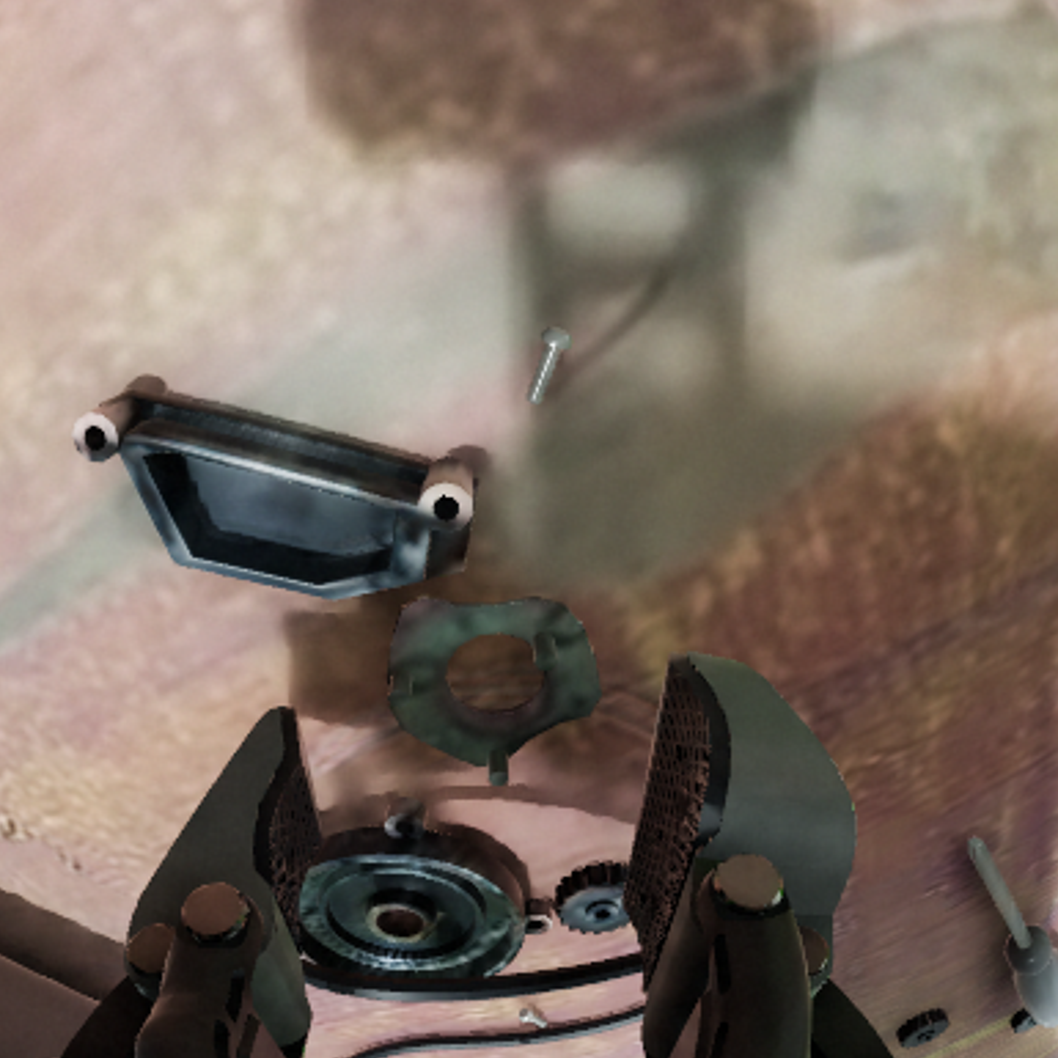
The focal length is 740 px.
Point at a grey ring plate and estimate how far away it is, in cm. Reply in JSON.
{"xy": [556, 696], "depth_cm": 13.5}
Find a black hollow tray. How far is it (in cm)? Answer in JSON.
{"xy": [322, 526], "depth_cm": 11.6}
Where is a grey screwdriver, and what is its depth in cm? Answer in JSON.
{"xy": [1048, 996], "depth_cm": 18.1}
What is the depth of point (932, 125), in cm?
8.5
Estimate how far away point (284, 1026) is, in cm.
8.7
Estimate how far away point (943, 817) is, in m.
0.157
